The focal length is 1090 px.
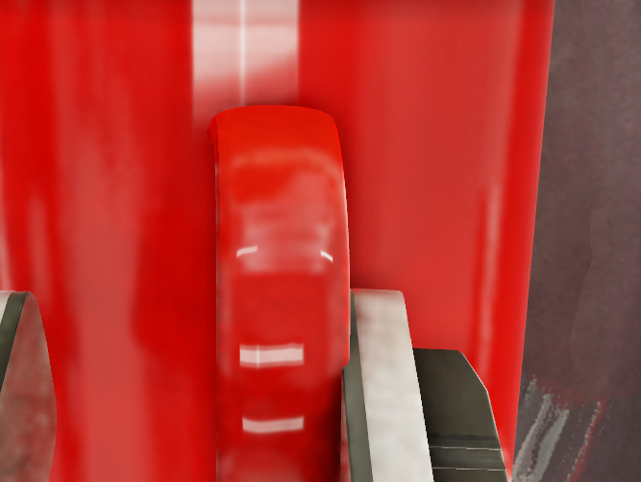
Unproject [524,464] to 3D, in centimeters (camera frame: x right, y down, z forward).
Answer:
(3.9, 4.3, 21.0)

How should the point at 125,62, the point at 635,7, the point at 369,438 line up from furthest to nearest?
the point at 635,7
the point at 125,62
the point at 369,438

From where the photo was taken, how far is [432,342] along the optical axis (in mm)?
133

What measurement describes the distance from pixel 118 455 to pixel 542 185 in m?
0.11

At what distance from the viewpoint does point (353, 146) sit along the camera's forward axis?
0.12 meters

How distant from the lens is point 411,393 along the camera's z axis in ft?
0.31

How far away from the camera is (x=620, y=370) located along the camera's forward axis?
198mm

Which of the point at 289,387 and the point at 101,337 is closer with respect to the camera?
the point at 289,387

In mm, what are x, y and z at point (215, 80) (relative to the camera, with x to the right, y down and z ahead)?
(-11, -17, 118)

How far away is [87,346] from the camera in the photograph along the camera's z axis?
13.0 cm

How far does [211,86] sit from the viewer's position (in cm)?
11.8

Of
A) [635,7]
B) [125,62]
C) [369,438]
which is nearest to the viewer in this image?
[369,438]

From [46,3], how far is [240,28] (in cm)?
2.3

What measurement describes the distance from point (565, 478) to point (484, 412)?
4.49 inches

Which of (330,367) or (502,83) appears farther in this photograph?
(502,83)

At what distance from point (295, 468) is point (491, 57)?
5.7cm

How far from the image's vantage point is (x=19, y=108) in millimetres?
129

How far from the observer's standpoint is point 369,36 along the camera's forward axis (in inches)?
4.69

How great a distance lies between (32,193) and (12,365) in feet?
0.12

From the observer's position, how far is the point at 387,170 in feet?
0.41

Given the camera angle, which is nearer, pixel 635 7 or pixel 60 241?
pixel 60 241

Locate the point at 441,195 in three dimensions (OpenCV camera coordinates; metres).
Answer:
(0.014, -0.005, 0.129)
